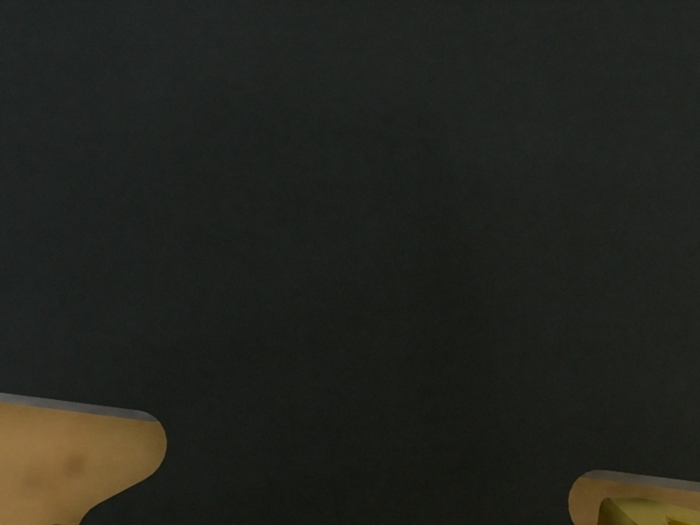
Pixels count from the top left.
Camera distance of the point at (499, 253)? -> 3.7 inches.
The point at (563, 326) is less than 1 inch from camera, true? -> No.
Report the depth value at the point at (230, 32). -> That's 4.1 inches.
Say the depth of the point at (555, 107). -> 4.0 inches or so.
how far is it the point at (555, 107) to the point at (230, 32) -> It comes to 2.0 inches.
